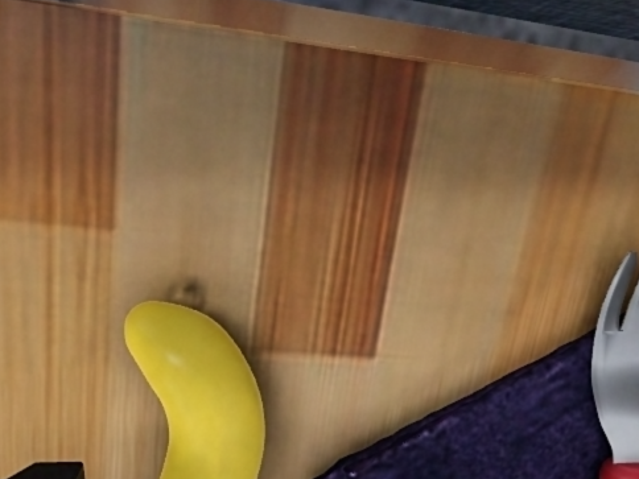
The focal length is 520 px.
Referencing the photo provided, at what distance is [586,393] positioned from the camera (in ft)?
0.438

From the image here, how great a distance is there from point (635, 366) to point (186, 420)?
4.21 inches

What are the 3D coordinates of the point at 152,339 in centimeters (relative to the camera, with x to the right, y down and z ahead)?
(-3.3, 2.0, 9.7)

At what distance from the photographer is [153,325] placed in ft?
0.322

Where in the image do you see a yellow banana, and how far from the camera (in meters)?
[194, 349], 0.097 meters

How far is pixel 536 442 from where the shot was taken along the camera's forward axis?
13.2cm

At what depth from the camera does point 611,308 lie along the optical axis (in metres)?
0.128

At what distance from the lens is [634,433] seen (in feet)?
0.429

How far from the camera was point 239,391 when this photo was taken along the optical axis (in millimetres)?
100

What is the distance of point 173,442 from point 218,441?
0.011 metres

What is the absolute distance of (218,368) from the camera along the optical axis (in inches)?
3.86

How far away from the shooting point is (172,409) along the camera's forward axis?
0.322 feet

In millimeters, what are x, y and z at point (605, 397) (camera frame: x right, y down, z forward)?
(67, 40, 129)
